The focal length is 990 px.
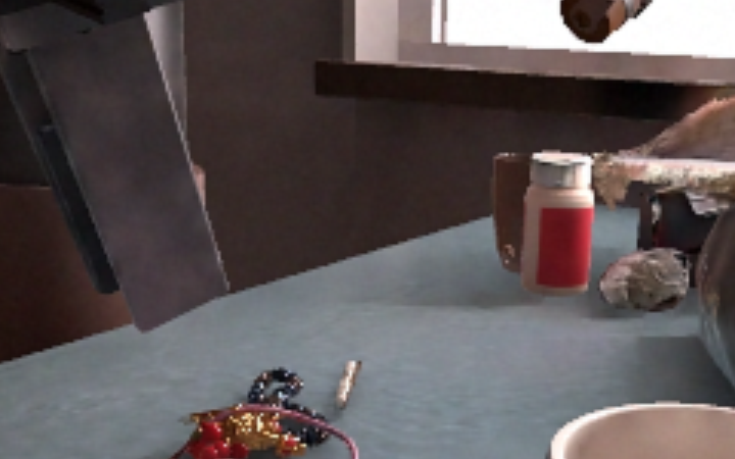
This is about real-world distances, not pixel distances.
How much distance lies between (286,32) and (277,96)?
8.7cm

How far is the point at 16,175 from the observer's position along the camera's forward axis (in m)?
0.642

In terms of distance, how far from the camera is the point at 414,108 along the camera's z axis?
50.43 inches

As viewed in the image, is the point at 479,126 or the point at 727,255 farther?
the point at 479,126

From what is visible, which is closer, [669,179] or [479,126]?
[669,179]

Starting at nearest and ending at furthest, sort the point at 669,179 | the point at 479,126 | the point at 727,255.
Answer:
the point at 727,255 → the point at 669,179 → the point at 479,126

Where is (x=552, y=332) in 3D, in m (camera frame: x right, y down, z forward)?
(0.112, 0.062, 0.588)

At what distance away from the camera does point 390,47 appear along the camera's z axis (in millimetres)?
1388

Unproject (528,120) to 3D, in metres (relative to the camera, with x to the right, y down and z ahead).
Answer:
(0.194, -0.131, 1.191)

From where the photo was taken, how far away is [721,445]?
23.9cm

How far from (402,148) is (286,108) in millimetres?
192

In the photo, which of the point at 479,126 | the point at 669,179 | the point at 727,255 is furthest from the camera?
the point at 479,126

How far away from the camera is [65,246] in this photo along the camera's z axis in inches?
25.24

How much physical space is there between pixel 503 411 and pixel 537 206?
0.773 ft

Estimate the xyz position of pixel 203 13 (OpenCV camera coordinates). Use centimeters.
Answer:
(-22.2, -29.7, 145.6)

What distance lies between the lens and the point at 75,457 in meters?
0.410

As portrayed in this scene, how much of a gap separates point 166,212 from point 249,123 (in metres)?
1.230

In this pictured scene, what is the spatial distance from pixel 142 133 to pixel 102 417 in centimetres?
26.8

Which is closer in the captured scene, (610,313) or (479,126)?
(610,313)

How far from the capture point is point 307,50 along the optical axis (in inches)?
53.66

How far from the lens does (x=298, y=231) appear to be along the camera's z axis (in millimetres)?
1422

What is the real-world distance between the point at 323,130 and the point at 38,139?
1142 mm

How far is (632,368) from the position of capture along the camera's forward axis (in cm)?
52.0
